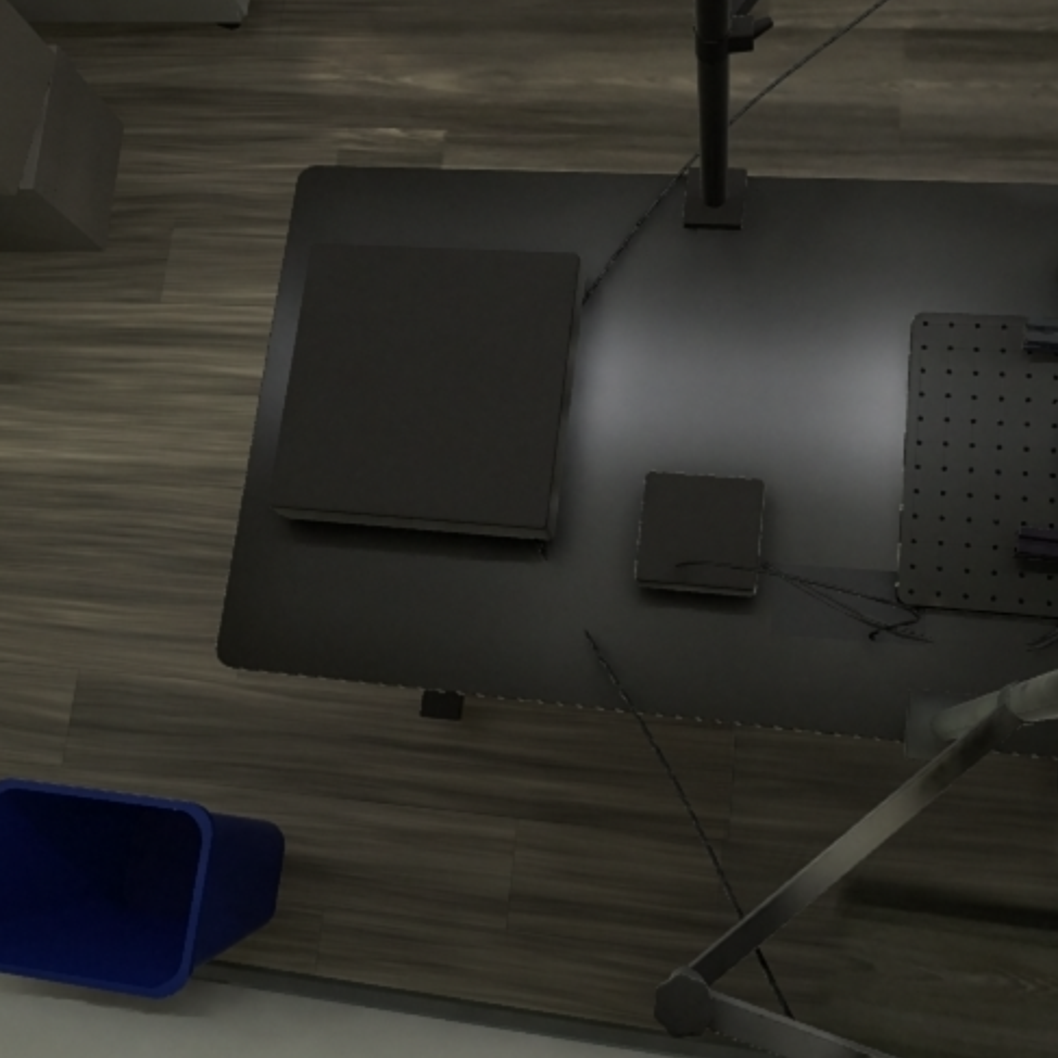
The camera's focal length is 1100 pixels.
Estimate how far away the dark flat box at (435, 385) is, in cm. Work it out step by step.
Actual size ≈ 30.5 cm
Endpoints: (289, 373), (570, 397)
Size in the image = √((570 - 289)² + (397 - 373)²) = 282 px
Distance from the camera = focal length × actual size / size in the image = 1100 × 30.5 / 282 = 119.0 cm
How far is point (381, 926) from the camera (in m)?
1.886
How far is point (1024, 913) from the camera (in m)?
1.738
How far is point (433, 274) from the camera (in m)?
1.169
